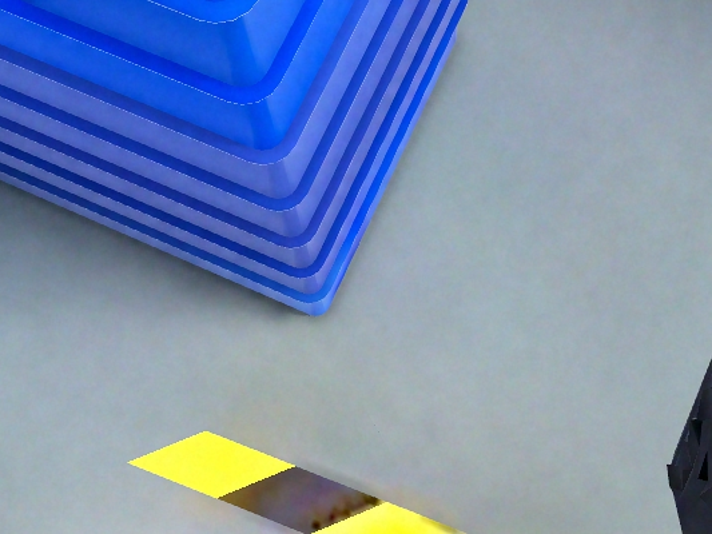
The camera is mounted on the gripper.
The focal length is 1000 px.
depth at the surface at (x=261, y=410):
0.743 meters
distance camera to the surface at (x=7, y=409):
0.751 meters
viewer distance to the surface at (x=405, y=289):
0.766 meters
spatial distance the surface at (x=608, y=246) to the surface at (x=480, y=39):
0.203 meters
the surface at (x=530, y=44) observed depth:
0.822 meters
